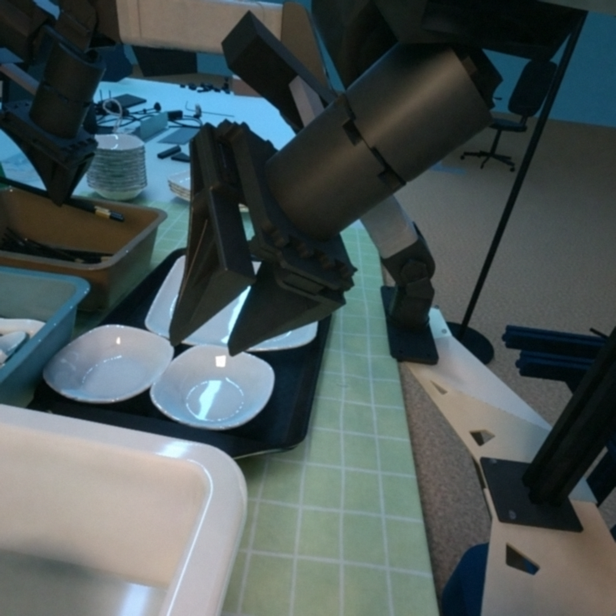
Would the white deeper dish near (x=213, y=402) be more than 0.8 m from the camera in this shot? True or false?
False
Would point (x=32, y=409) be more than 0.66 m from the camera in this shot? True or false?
False
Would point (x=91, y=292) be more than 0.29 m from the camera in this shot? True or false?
True
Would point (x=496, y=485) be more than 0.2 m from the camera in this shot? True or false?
True
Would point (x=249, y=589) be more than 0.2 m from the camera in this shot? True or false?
True
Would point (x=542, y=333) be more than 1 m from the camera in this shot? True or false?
False
